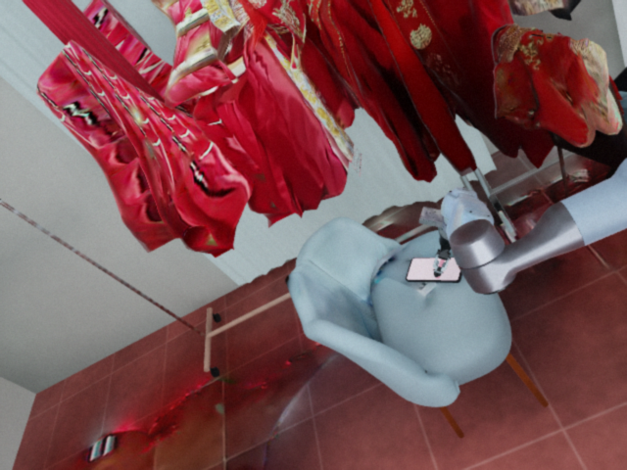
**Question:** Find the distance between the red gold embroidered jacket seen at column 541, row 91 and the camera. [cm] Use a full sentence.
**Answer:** The red gold embroidered jacket seen at column 541, row 91 has a depth from the camera of 137 centimetres.

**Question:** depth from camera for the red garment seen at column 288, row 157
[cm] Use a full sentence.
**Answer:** The estimated depth of the red garment seen at column 288, row 157 from the camera is 156 centimetres.

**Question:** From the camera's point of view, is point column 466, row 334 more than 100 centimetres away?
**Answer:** Yep.

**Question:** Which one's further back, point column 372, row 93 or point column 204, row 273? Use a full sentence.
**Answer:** As for point column 372, row 93 and point column 204, row 273, the farther away is point column 204, row 273.

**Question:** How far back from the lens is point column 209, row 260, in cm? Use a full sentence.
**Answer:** In this image, the depth of point column 209, row 260 is roughly 275 centimetres.

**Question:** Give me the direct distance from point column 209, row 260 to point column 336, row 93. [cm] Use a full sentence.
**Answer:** The 3D distance between point column 209, row 260 and point column 336, row 93 comes to 147 centimetres.

